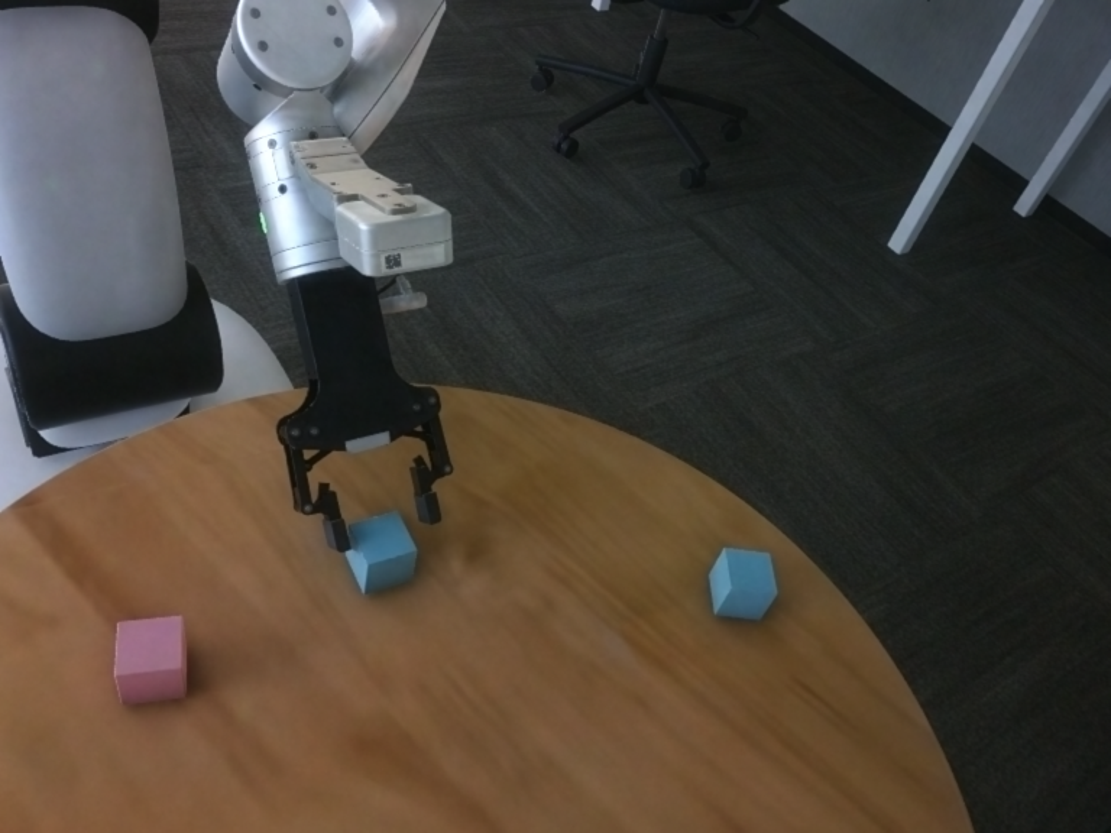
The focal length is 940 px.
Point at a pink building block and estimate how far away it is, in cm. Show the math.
Location: (143, 644)
Edge pixels: (146, 619), (154, 701)
Size in the image = √((154 - 146)² + (701 - 619)²) = 82 px
True size ≈ 4.1 cm
Distance = focal length × true size / size in the image = 940 × 4.1 / 82 = 47.0 cm
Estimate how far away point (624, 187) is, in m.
2.396
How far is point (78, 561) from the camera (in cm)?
51.8
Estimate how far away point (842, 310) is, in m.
2.218
